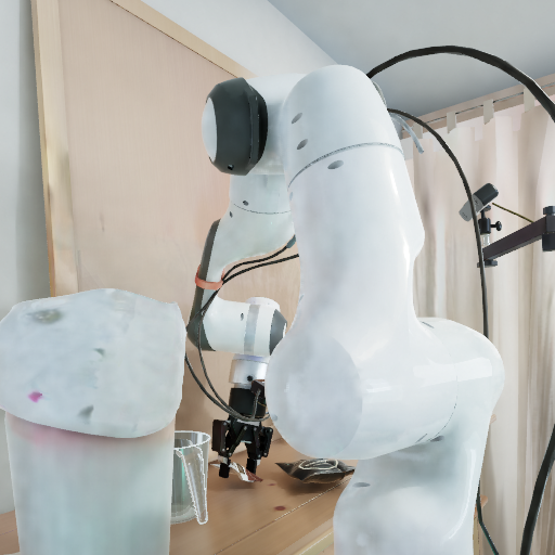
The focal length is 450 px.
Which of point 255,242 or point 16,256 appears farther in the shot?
point 16,256

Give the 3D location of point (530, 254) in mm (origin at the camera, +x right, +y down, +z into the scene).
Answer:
(1069, -80, 2123)

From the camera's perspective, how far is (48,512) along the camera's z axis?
0.409m

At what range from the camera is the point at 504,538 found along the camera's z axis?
2.039 metres

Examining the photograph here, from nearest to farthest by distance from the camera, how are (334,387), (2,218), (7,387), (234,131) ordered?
(334,387) → (7,387) → (234,131) → (2,218)

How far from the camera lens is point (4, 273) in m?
0.783

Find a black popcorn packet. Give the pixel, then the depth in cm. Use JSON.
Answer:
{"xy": [313, 472], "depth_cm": 79.5}

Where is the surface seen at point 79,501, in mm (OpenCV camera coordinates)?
(-198, 224, 411)

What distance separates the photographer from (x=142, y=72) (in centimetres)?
105.8

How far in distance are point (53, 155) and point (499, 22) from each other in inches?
67.17

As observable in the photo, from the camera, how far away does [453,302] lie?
226.7cm

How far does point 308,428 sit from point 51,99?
2.708 ft

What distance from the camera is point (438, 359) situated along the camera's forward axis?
353 millimetres

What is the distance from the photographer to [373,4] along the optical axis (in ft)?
5.518

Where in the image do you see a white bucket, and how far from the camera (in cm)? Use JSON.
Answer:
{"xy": [85, 525], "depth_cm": 41.0}

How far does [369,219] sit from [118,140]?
2.459 feet

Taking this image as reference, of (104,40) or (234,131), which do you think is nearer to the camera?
(234,131)

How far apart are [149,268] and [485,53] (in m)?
0.701

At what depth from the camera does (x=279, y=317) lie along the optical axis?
32.07 inches
